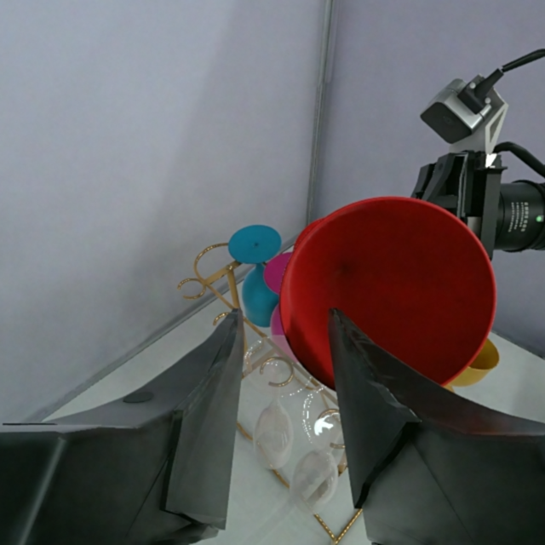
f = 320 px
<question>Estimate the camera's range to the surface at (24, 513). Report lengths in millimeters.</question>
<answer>About 27mm.</answer>
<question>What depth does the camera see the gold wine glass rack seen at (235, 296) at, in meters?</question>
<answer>About 0.465m.</answer>
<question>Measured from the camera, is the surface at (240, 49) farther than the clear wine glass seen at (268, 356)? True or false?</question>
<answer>True.</answer>
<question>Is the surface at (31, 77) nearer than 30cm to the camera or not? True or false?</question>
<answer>False.</answer>
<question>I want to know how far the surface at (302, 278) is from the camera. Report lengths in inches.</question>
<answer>About 7.8in.</answer>
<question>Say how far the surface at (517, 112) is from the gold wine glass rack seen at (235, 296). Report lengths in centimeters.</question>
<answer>About 59.8cm.</answer>
